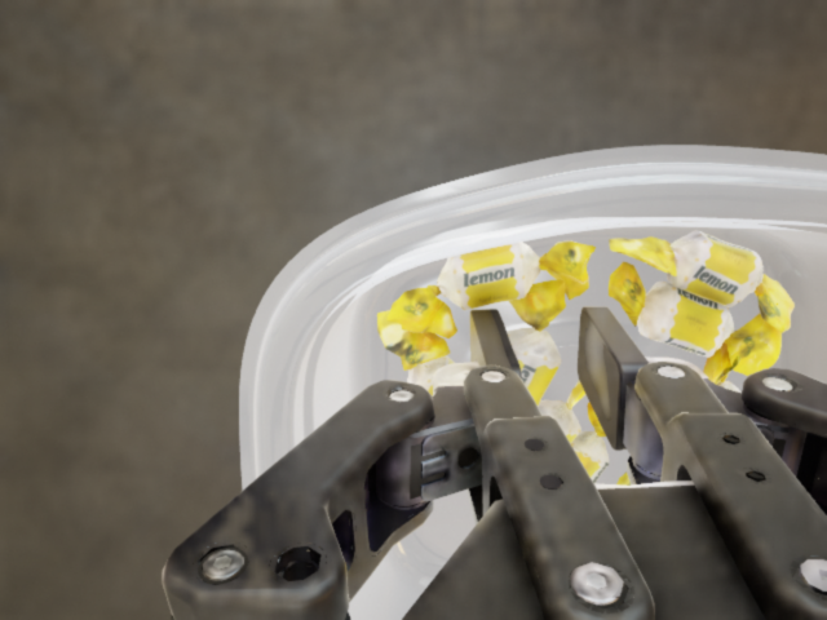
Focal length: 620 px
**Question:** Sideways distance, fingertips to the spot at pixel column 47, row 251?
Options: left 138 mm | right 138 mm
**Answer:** left 138 mm

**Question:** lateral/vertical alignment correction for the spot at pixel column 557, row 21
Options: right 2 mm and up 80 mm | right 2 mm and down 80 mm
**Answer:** right 2 mm and up 80 mm

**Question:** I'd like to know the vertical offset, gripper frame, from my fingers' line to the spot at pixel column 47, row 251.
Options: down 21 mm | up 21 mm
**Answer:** up 21 mm

